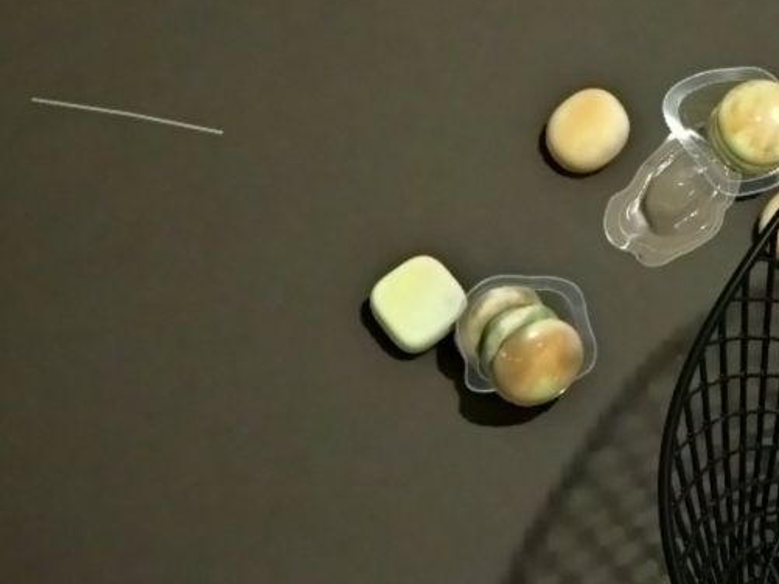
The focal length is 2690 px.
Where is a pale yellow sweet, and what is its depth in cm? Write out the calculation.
Pixel: (412, 286)
Opposite edges: (384, 329), (453, 277)
Apparent size = √((453 - 384)² + (329 - 277)²) = 86 px
Actual size ≈ 2.3 cm
Distance from the camera = focal length × actual size / apparent size = 2690 × 2.3 / 86 = 71.9 cm
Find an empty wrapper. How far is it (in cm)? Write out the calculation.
Pixel: (670, 185)
Opposite edges: (632, 179), (703, 243)
Apparent size = √((703 - 632)² + (243 - 179)²) = 96 px
Actual size ≈ 2.6 cm
Distance from the camera = focal length × actual size / apparent size = 2690 × 2.6 / 96 = 72.9 cm
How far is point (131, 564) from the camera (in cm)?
68.9
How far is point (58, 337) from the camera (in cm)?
72.1
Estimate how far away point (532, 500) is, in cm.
69.4
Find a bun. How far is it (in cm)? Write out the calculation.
Pixel: (594, 125)
Opposite edges: (556, 161), (617, 101)
Apparent size = √((617 - 556)² + (161 - 101)²) = 86 px
Actual size ≈ 2.4 cm
Distance from the camera = focal length × actual size / apparent size = 2690 × 2.4 / 86 = 75.1 cm
